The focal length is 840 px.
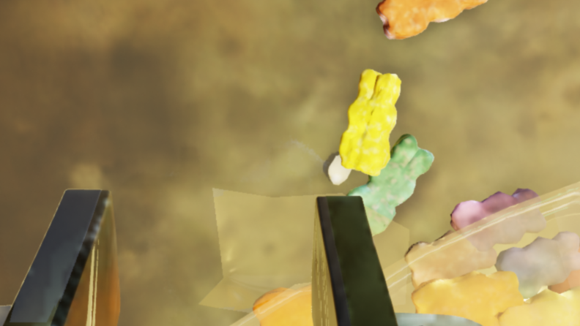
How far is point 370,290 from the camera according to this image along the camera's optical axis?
0.099m

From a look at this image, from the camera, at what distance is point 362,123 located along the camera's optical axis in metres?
0.225

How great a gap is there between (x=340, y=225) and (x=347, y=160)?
0.369 ft

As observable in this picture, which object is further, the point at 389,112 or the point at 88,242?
the point at 389,112

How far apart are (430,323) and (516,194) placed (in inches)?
5.40

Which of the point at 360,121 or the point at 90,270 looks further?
the point at 360,121

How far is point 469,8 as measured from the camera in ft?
0.752

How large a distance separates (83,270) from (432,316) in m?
0.043

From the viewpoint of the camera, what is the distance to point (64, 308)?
9.4 cm

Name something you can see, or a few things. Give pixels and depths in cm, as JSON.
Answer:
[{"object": "yellow gummy bear", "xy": [368, 115], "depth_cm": 22.4}, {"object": "green gummy bear", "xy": [403, 172], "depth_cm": 22.6}, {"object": "orange gummy bear", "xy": [437, 3], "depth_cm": 22.5}]

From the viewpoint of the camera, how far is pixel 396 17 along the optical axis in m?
0.225

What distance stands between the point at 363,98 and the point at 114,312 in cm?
11.7

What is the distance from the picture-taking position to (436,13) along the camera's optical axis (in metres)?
0.225

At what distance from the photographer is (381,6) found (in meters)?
0.225

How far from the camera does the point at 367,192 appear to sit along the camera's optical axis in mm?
226

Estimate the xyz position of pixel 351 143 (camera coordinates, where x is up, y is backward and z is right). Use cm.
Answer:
(0.5, -22.6, 1.7)

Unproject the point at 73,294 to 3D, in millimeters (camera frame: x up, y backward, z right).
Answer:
(-15, -97, -25)
